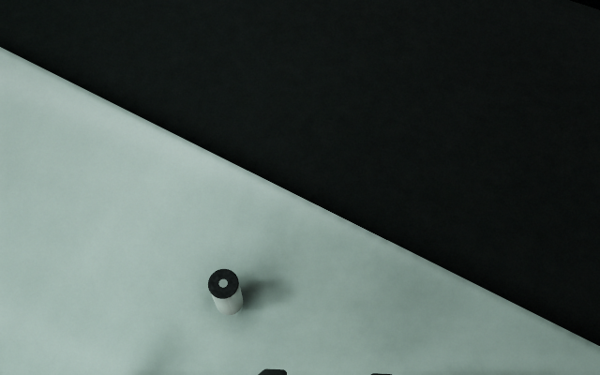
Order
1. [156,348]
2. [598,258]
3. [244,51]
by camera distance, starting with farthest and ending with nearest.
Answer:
[244,51] → [598,258] → [156,348]

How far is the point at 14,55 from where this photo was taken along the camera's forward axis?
19.8cm

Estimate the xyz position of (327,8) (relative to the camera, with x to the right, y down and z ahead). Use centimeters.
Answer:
(1.0, -6.6, 21.9)

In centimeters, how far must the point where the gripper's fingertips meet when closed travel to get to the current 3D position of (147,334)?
7.1

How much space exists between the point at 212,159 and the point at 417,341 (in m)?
0.081

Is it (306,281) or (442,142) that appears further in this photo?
(442,142)

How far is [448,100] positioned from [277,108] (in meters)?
0.059

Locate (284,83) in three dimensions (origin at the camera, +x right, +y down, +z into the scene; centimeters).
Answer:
(-0.5, -3.6, 20.4)

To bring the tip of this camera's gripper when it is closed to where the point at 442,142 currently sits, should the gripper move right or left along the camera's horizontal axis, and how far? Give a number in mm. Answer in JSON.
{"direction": "right", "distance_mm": 44}

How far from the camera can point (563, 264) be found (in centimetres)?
17.9

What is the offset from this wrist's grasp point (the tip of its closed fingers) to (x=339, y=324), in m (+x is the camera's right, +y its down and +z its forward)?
(0.008, 0.000, 0.057)

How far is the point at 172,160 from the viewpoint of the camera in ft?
0.601

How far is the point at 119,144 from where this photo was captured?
185 mm

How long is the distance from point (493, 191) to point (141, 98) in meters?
0.120

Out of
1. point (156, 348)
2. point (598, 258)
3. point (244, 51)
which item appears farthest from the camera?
point (244, 51)

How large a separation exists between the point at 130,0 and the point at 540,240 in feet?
0.540

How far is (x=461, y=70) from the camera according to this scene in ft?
0.683

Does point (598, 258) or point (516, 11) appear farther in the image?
point (516, 11)

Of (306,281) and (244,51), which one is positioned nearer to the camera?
(306,281)

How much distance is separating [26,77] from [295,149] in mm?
92

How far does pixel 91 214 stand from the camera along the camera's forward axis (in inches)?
6.90

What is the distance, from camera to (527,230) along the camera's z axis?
183 mm

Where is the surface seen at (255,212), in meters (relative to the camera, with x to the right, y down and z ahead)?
(-0.013, 0.007, 0.177)

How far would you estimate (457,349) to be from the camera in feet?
0.529

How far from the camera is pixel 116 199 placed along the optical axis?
0.177 metres

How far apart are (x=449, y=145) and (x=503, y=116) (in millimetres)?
23
